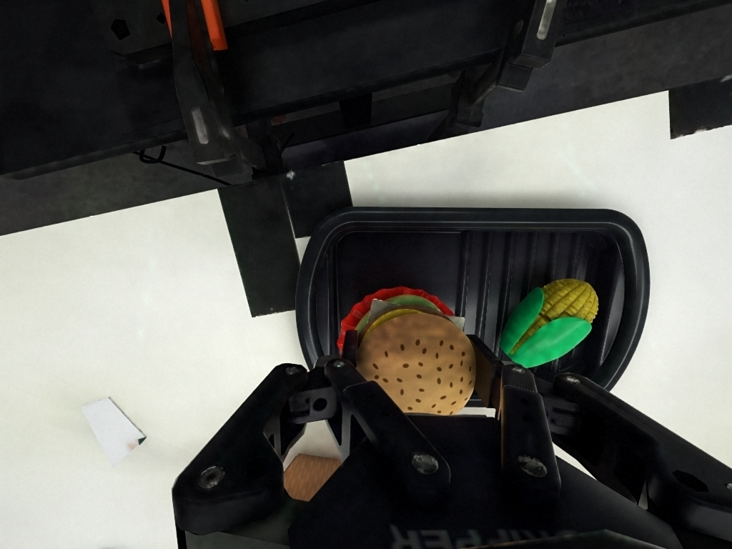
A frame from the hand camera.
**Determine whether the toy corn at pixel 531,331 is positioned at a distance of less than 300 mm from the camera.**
yes

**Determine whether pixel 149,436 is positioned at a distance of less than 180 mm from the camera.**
no

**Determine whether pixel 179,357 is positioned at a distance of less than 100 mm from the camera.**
no

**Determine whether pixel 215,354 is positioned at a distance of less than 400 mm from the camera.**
yes

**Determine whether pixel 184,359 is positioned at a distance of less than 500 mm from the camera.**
yes

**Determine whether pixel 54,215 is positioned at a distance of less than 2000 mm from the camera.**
yes

